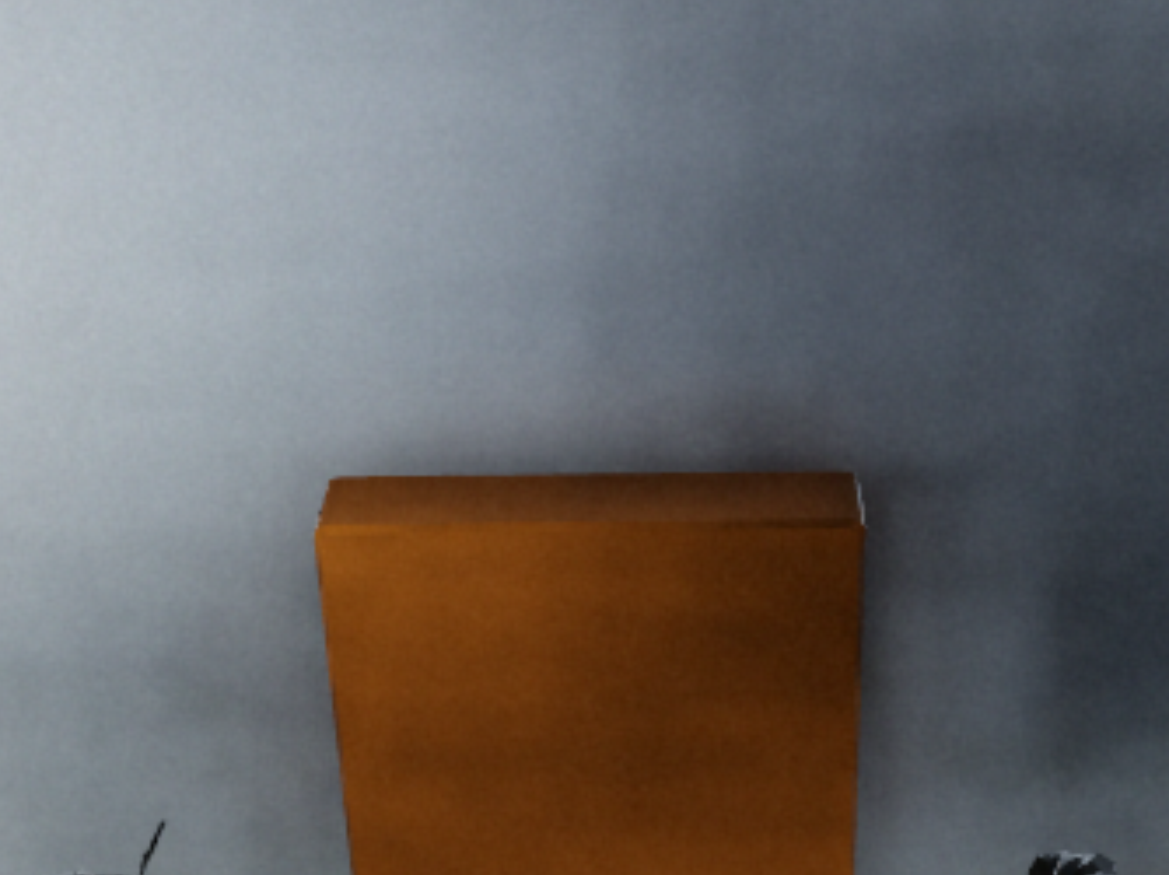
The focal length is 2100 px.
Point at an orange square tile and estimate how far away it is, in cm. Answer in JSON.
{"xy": [502, 649], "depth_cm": 10.1}
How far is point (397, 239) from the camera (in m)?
0.097
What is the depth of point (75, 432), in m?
0.102
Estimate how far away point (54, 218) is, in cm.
9.7
